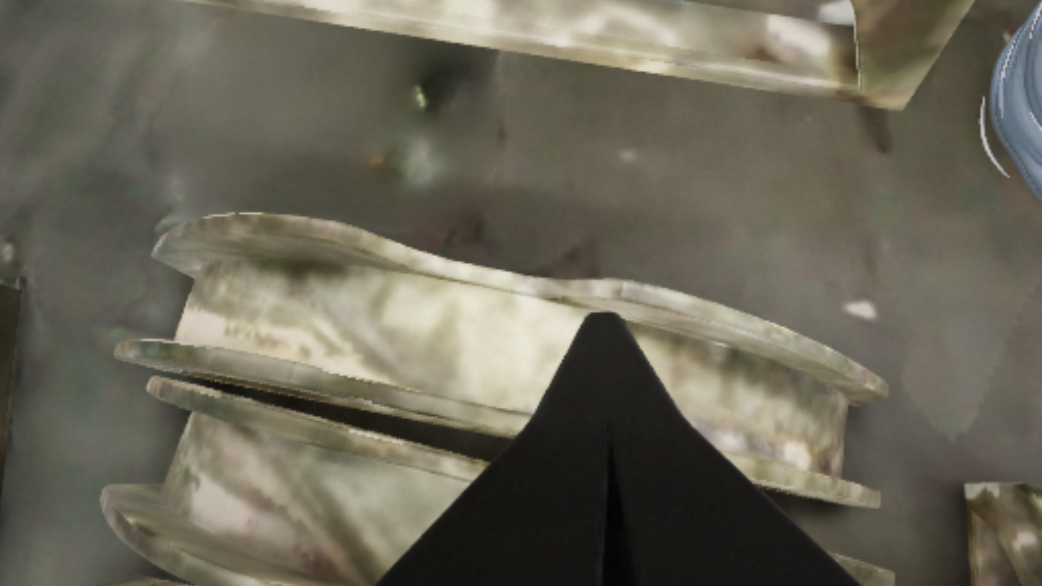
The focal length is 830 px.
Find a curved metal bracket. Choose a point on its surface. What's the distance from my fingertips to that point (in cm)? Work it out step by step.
Where the fingertips would meet: pixel (602, 346), depth ≈ 11.7 cm
Curved metal bracket: pixel (242, 311), depth ≈ 17.8 cm
Forward = object depth − fingertip depth = 17.8 − 11.7 = 6.1 cm
Right of the fingertips ≈ -7.9 cm
Down from the fingertips ≈ 0.4 cm
Total distance = √(forward² + right² + down²) = √(6.1² + (-7.9)² + 0.4²) = 10.0 cm
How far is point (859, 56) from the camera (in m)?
0.110
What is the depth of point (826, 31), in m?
0.121
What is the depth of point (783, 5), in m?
0.120
